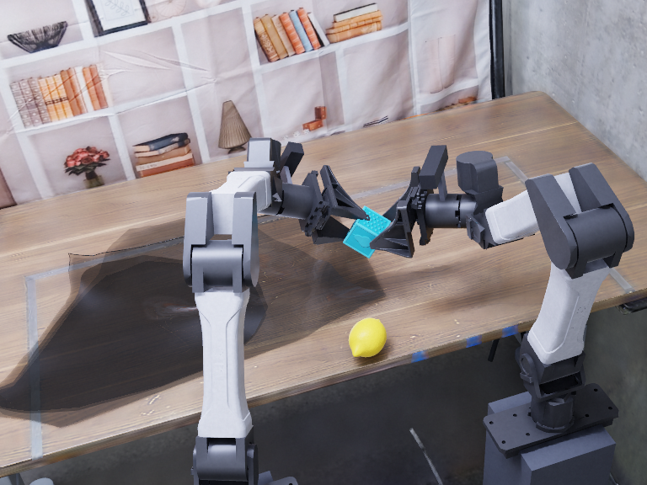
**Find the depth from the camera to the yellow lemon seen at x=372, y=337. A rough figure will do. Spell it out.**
Five feet.

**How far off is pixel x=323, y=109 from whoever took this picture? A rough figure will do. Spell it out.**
Seven feet.

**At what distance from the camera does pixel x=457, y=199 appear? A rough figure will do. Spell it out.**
Five feet.

